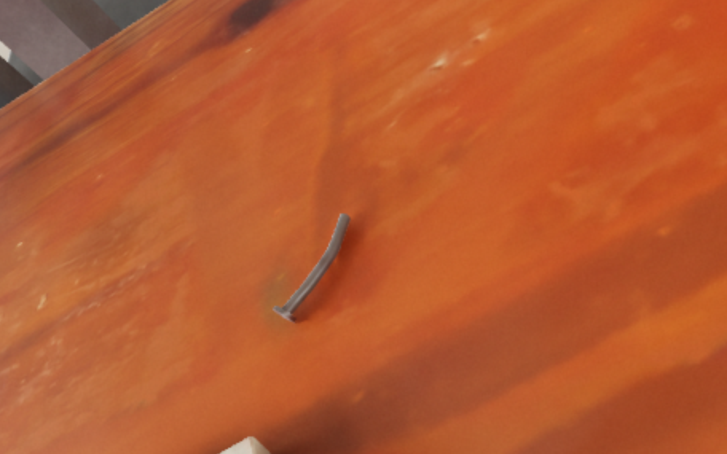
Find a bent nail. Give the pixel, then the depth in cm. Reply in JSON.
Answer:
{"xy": [324, 262], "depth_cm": 14.3}

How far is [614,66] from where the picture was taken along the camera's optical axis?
0.138 m

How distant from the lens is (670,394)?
99 millimetres

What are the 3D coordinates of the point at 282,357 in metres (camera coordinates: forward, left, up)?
(0.139, 0.013, -0.022)

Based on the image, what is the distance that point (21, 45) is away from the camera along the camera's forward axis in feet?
2.072

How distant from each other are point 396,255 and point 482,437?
0.039 metres

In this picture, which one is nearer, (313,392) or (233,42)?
(313,392)

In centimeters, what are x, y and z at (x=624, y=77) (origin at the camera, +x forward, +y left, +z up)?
(13.5, -4.5, 2.6)

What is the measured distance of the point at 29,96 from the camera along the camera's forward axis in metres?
0.273

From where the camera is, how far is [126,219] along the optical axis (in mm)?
192

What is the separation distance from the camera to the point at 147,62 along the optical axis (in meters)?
0.242

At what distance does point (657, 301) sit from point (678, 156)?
1.00 inches

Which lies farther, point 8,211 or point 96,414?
point 8,211

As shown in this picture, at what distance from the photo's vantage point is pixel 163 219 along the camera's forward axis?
18.4 centimetres

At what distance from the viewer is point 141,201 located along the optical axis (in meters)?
0.193

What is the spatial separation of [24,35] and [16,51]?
0.015 meters

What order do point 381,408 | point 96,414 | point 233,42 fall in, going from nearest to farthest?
point 381,408, point 96,414, point 233,42

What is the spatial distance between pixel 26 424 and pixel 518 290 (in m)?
0.101
